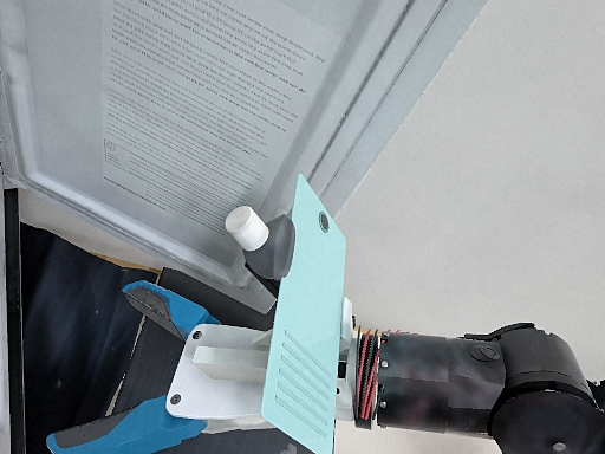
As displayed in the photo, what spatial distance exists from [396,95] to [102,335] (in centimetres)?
41.0

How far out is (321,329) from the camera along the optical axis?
0.909 ft

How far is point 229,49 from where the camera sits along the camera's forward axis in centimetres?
32.7

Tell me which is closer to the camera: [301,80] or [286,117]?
[301,80]

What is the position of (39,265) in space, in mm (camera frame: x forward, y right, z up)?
(548, -295, -43)

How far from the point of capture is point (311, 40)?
30.3cm

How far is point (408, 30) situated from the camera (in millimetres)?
271

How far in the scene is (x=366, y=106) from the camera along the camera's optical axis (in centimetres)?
31.5

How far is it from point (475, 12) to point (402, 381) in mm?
204

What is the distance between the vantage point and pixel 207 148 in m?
0.403

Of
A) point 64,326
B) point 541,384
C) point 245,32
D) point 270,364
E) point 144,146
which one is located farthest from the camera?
point 64,326

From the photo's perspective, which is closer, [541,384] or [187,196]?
[541,384]

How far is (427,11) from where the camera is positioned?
26.0cm

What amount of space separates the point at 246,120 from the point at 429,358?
21.2 cm

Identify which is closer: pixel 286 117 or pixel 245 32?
pixel 245 32

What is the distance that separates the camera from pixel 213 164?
415 mm

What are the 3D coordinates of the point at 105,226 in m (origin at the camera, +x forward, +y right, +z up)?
(0.534, -0.215, 0.001)

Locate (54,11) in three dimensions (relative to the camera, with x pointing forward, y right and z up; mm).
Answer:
(356, -180, 157)

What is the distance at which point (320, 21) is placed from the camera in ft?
0.959

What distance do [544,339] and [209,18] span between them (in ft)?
0.943

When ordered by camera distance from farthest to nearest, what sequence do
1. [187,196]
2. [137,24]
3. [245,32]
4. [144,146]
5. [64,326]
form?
[64,326], [187,196], [144,146], [137,24], [245,32]

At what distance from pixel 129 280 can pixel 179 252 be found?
0.095 metres

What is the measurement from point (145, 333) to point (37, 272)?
138 millimetres
